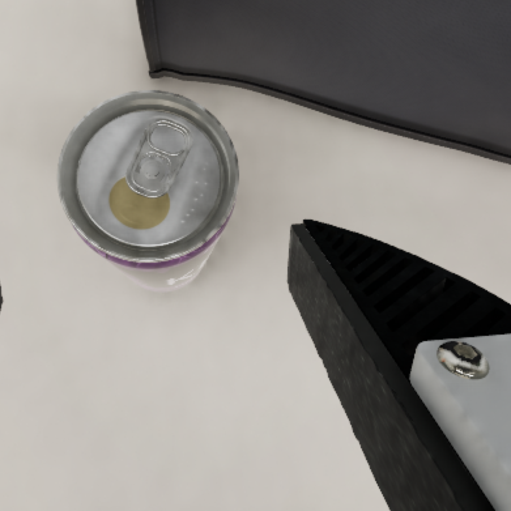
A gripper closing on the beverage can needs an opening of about 2.2 inches.
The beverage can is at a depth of 5.1 inches.
